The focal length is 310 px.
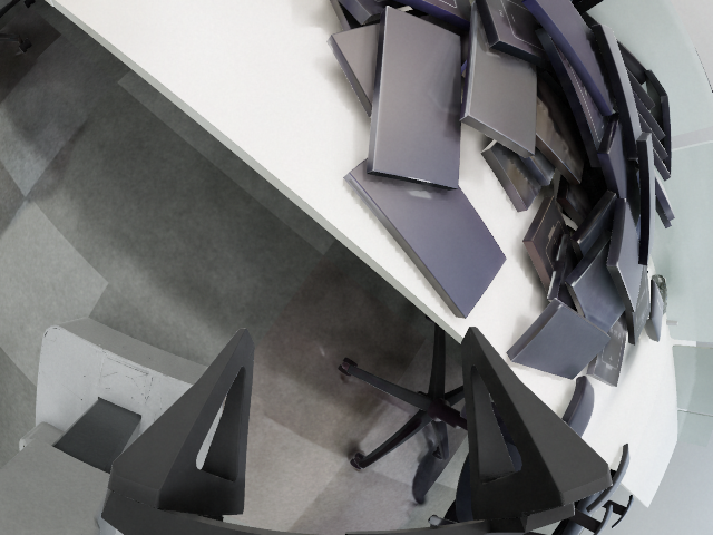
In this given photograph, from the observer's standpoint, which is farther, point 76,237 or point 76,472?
point 76,237

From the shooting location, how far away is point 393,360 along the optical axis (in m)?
1.092

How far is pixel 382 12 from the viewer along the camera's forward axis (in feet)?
0.821

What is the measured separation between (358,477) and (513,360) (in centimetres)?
99.1

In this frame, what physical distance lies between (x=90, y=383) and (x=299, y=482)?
2.560ft

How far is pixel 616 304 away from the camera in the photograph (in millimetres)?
368

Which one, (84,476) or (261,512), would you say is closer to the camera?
(84,476)

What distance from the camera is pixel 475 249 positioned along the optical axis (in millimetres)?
319

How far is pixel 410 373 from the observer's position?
3.663 feet

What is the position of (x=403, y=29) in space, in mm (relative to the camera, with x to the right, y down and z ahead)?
(48, -241, 251)

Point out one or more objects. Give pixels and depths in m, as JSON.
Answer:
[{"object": "flat dark grey box", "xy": [400, 112], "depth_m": 0.261}]

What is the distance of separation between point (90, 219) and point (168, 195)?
0.930 ft

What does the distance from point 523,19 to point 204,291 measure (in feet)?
3.187

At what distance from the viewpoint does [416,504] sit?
3.666 feet

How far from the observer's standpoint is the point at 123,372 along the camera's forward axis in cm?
55.0

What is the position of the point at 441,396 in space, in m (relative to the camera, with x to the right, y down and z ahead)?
(0.288, 0.435, 0.970)

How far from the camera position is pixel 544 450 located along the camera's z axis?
0.200 feet

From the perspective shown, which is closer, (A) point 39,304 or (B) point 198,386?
(B) point 198,386
